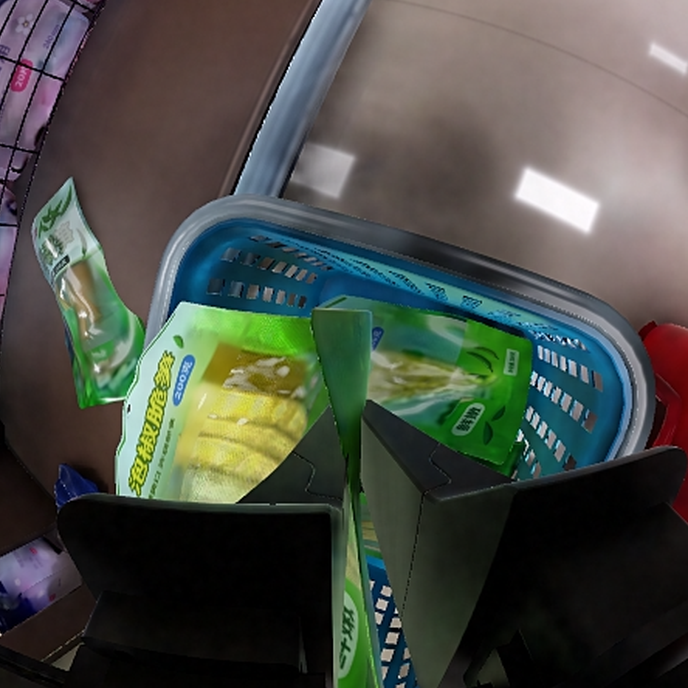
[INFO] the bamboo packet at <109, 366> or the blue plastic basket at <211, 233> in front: The blue plastic basket
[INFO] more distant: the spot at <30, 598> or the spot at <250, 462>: The spot at <30, 598>
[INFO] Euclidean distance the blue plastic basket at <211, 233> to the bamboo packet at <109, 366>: 185 mm
